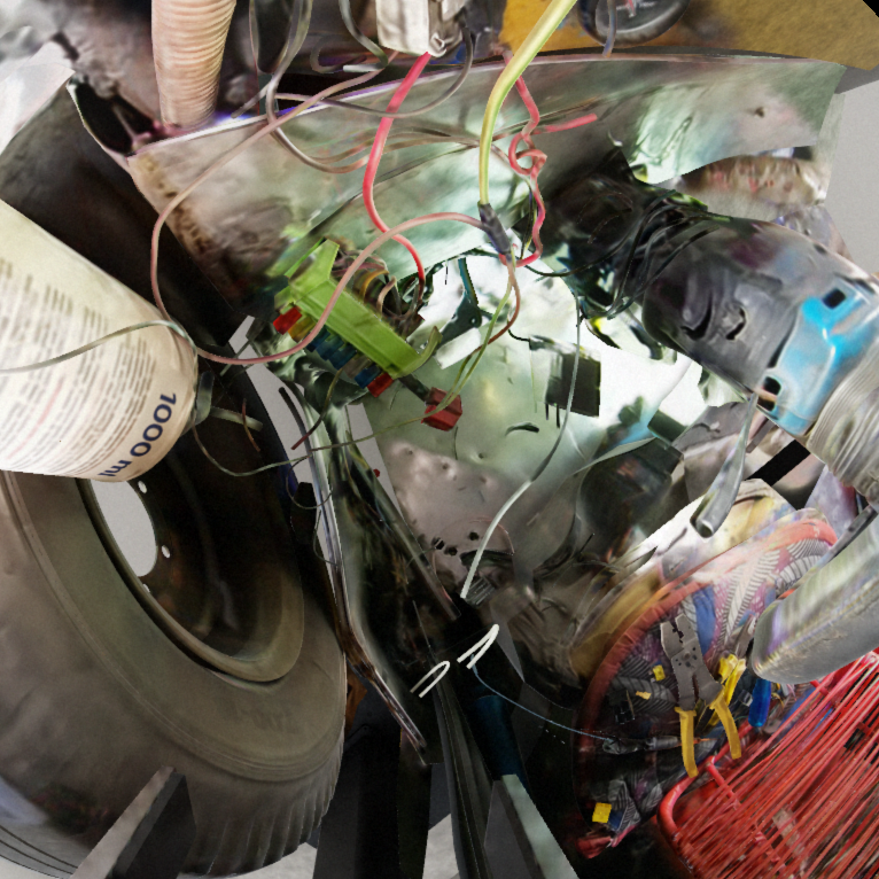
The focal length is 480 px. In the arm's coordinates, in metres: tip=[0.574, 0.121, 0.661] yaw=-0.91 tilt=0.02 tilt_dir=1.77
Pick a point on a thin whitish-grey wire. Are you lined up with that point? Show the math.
Thin whitish-grey wire: at (507, 505)
Spot straight below the gripper: (370, 537)
Gap right in the image ≈ 0.098 m
Gap up in the image ≈ 0.069 m
Image right, in the arm's axes = (cos(yaw), sin(yaw)) = (cos(-0.91), sin(-0.91)) = (0.614, -0.790)
Image up, in the arm's axes = (-sin(yaw), cos(yaw)) = (0.790, 0.614)
Move = gap right · image right + gap up · image up = 0.098 · (0.614, -0.790) + 0.069 · (0.790, 0.614) = (0.115, -0.035) m
Target = tip + move = (0.574, 0.121) + (0.115, -0.035) = (0.689, 0.086) m
Distance to move = √(0.115² + (-0.035)²) = 0.120 m
Lined up (within 0.02 m)? 0.120 ≥ 0.02, so no
